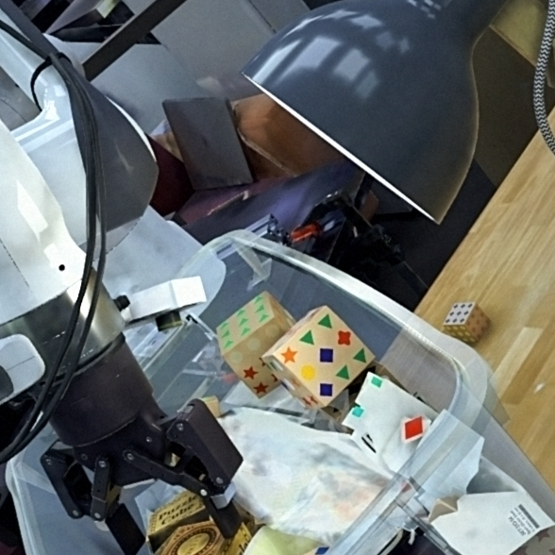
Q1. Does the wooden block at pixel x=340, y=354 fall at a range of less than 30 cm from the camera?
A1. no

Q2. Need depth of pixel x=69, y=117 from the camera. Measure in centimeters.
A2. The camera sees pixel x=69, y=117 at a depth of 72.0 cm.

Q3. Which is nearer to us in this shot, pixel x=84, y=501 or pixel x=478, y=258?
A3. Between pixel x=84, y=501 and pixel x=478, y=258, the one that comes first in depth is pixel x=84, y=501.

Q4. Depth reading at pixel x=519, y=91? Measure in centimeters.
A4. The range from the camera to pixel x=519, y=91 is 186.7 cm.

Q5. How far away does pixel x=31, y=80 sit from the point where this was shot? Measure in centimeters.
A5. The estimated depth of pixel x=31, y=80 from the camera is 75.1 cm.

